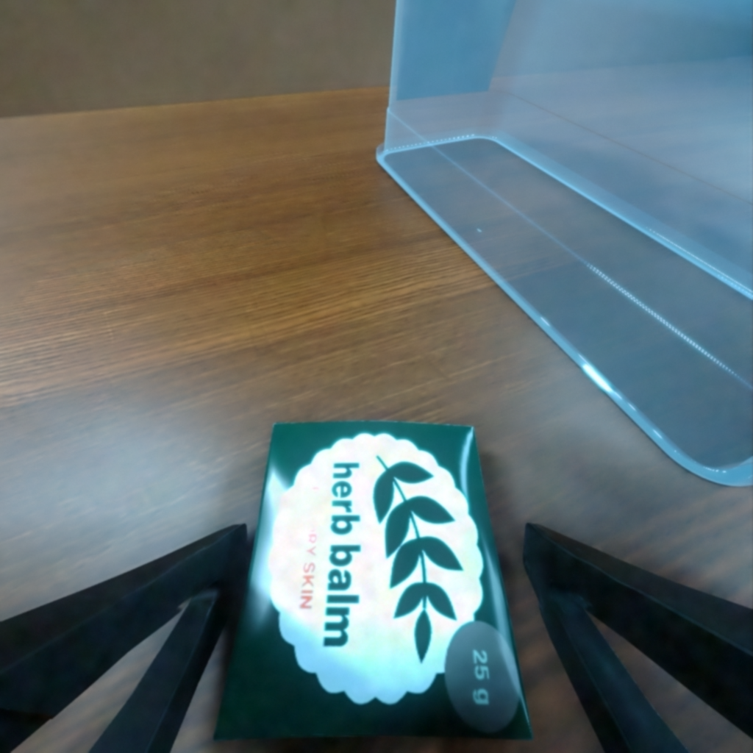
Operator: Determine the lateral and vertical displacement of the end effector required to align it with the surface at column 145, row 445 in the gripper's frame. Use centimetres. Leave out the unit. Count right and down as positive.
Robot: (-9.0, -2.2)
Operator: Estimate the sideways and vertical offset of the surface at column 293, row 253 from the gripper's line of sight. Use centimetres. Leave out the unit. Count right and down as positive.
Robot: (-5.2, -11.6)
Operator: If I'm the end effector, what's the offset to the surface at column 687, row 487 from my fingertips? Use centimetres. Leave out the unit. Count right and down and forward as positive.
Robot: (11.5, -0.8, 1.7)
Operator: Compute the distance along the gripper's forward axis from the finger tips to the surface at column 293, row 253. Use centimetres. Leave out the unit.
Robot: 10.0
